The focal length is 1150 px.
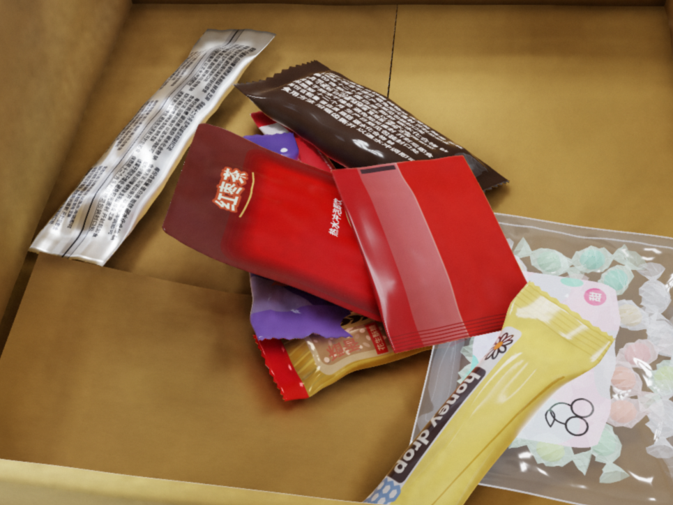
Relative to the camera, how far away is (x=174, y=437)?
383 mm

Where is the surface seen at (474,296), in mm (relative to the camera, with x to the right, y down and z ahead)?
(47, 15, 395)

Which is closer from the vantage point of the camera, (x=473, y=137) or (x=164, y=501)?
(x=164, y=501)

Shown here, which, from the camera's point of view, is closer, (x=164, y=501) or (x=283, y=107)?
(x=164, y=501)

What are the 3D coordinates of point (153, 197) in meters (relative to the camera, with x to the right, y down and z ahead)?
(-0.071, -0.021, 0.450)

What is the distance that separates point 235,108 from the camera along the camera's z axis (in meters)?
0.503

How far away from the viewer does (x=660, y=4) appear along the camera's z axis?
0.538 metres

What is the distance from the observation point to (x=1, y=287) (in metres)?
0.420

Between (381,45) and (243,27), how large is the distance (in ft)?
0.220

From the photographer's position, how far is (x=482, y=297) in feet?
1.296

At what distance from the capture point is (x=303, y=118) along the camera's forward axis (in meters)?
0.465

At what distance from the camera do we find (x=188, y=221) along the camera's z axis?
1.267 ft

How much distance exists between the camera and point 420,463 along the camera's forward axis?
1.150 feet

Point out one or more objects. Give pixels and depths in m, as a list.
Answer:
- red flat packet (469, 279): 0.398 m
- dark brown snack pack (376, 134): 0.454 m
- silver stick pack (132, 169): 0.453 m
- red drink sachet (268, 217): 0.400 m
- yellow candy pack (518, 380): 0.353 m

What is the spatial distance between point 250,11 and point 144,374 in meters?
0.223

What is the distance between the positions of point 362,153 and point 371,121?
0.019 meters

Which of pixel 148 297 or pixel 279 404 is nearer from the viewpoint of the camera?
pixel 279 404

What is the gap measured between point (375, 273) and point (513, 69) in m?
0.159
